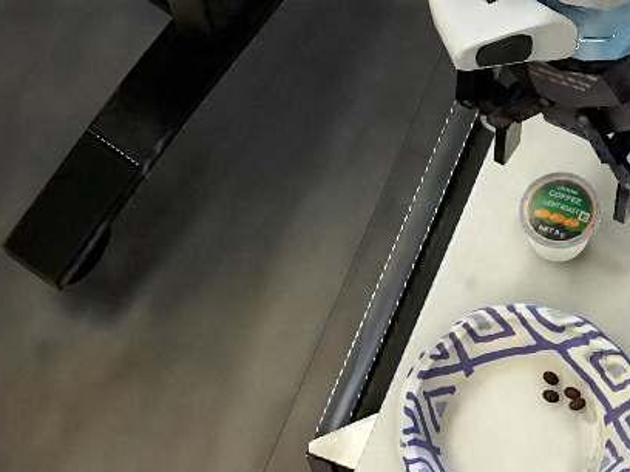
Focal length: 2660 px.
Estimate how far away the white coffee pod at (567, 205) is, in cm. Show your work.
Physical size ≈ 5.3 cm
Edge pixels: (531, 242), (590, 183)
Size in pixels = sqrt((590 - 531)^2 + (242 - 183)^2) = 83 px
Distance from the camera = focal length * physical size / size in pixels = 2660 * 5.3 / 83 = 169.9 cm
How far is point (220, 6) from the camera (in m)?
2.44
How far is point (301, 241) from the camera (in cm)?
261.0
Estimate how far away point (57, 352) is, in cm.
259.7
